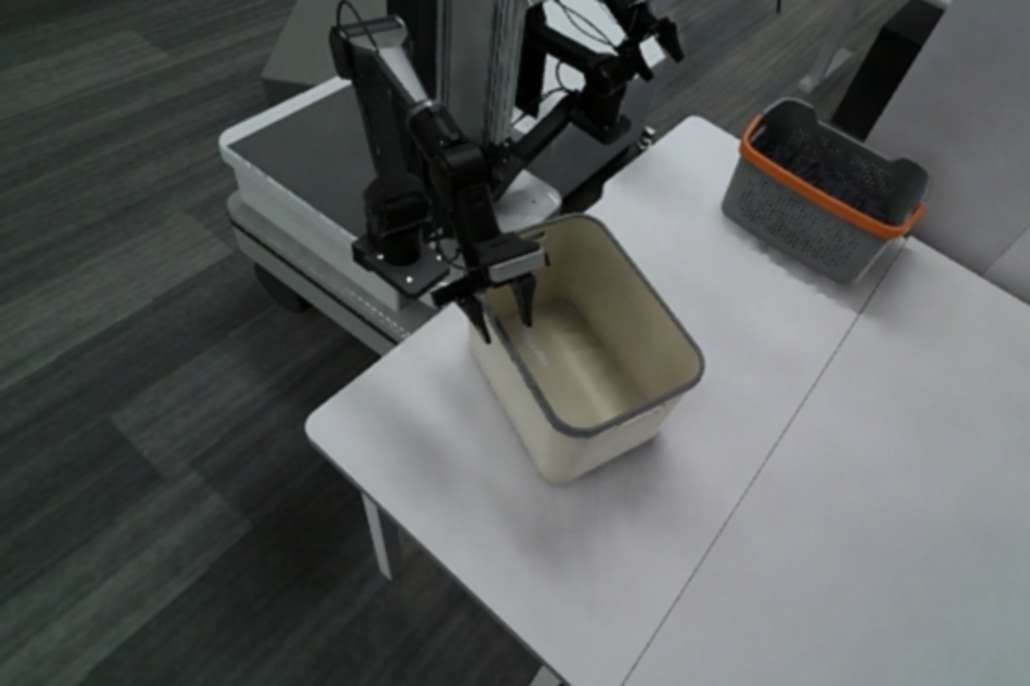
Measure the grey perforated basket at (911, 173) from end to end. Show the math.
True span ≈ 35.4 cm
Opposite edges: (738, 149), (902, 235)
Span in the image = √((902 − 738)² + (235 − 149)²) = 185 px
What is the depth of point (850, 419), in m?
1.189
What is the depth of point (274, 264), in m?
1.721
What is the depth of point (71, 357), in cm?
177.4
